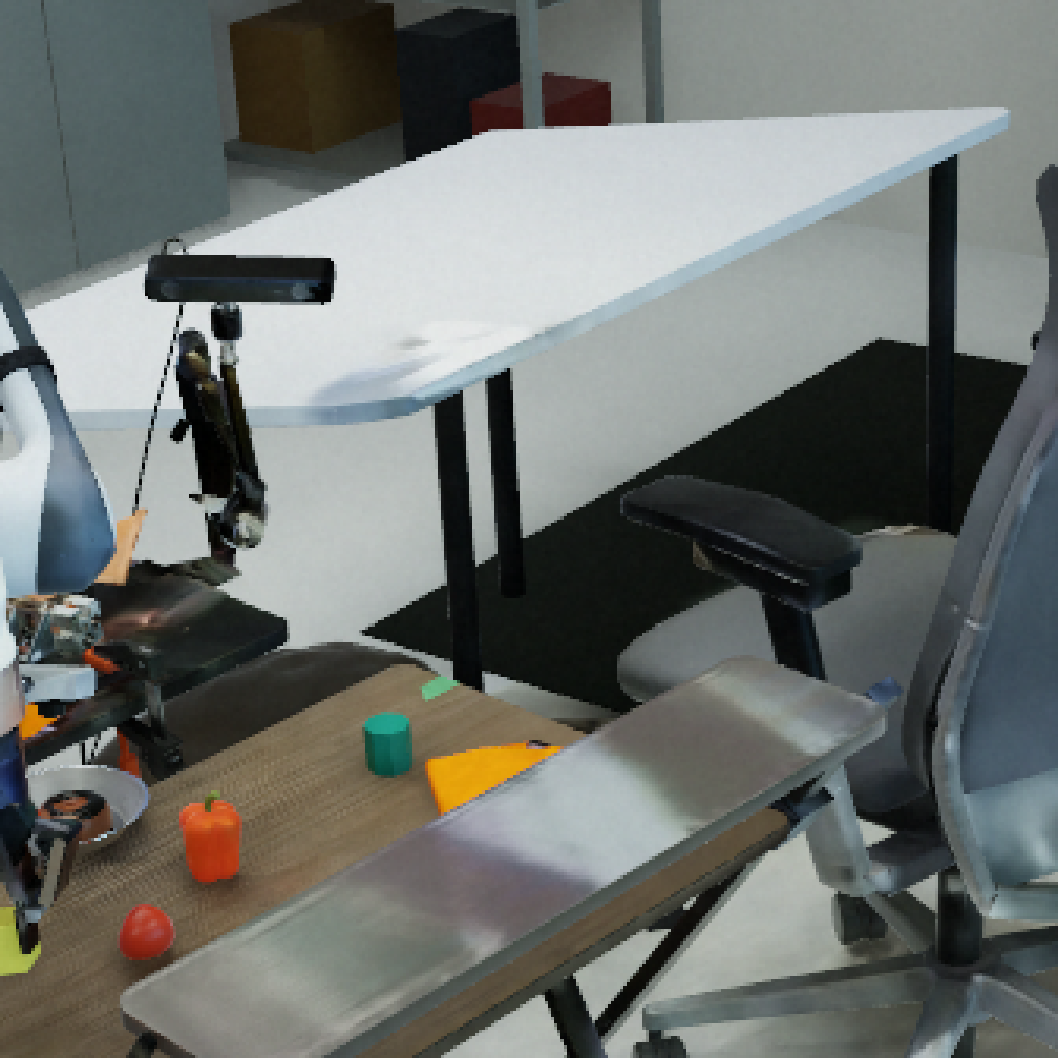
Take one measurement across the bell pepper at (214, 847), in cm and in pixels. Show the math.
Physical span ≈ 6.5 cm
Endpoints: (206, 797), (220, 878)
Apparent span = √((220 − 206)² + (878 − 797)²) = 82 px
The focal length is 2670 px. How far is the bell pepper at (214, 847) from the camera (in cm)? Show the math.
Depth = focal length × physical span ÷ apparent span = 2670 × 6.5 ÷ 82 = 211.6 cm
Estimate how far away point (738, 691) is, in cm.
202.1
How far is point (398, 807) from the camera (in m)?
2.165
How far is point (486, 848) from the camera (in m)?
1.841
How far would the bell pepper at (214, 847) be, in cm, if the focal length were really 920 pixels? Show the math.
Depth = focal length × physical span ÷ apparent span = 920 × 6.5 ÷ 82 = 72.9 cm
